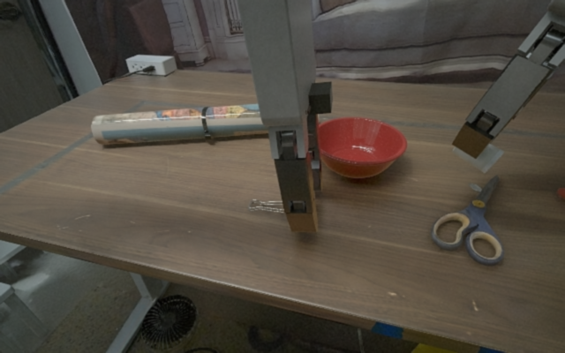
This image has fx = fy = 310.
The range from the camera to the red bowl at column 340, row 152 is 58.9 centimetres.
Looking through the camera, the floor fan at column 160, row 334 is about 111.4 centimetres away.
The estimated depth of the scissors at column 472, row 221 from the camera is 41.7 centimetres.
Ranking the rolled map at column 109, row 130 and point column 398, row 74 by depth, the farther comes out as point column 398, row 74.
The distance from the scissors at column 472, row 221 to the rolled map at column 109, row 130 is 64.7 centimetres.
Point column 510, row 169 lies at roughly 53.0 centimetres from the camera.
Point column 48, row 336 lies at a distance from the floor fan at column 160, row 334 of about 48.1 centimetres.
